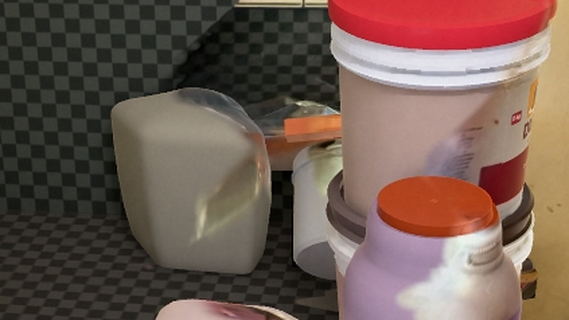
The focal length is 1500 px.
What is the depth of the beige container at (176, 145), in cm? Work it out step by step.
Physical span ≈ 21.3 cm
Edge pixels: (183, 89), (206, 271)
Span in the image = √((206 - 183)² + (271 - 89)²) = 183 px
Depth = focal length · physical span / span in the image = 1500 · 21.3 / 183 = 174.6 cm
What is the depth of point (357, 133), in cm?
138.2
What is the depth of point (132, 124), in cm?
172.7
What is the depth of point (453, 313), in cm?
122.7
